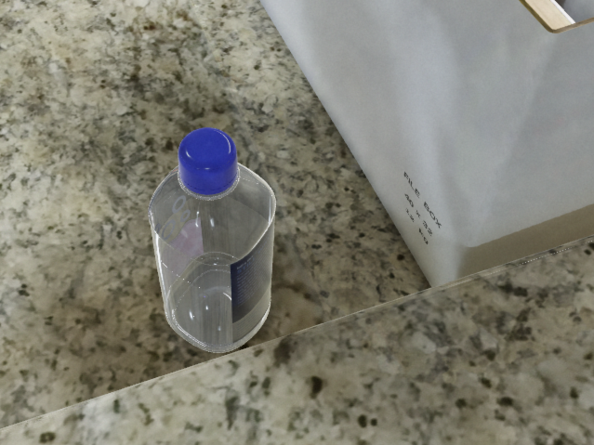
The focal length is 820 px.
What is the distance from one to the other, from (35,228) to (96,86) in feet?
0.457

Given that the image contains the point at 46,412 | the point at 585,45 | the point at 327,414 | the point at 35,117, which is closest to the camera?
the point at 585,45

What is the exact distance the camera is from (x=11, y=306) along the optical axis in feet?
1.815

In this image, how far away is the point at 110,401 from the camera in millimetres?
401

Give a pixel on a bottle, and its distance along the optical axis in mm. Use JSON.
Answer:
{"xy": [217, 231], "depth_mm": 429}

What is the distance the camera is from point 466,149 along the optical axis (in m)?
0.450

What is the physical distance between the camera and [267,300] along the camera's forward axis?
53.3cm

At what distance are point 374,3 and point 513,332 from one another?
0.207 meters

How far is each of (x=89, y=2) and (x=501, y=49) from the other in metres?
0.446

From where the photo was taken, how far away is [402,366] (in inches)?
16.50

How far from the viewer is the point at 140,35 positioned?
0.696 metres

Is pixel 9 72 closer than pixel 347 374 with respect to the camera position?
No

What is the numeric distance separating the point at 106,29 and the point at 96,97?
7.7 cm

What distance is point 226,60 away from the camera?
2.248ft

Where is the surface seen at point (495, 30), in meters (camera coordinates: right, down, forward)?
(0.093, -0.090, 0.384)

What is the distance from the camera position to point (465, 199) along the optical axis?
0.474m

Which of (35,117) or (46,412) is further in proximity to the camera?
(35,117)

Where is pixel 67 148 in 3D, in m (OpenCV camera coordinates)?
(-0.177, -0.057, 0.628)
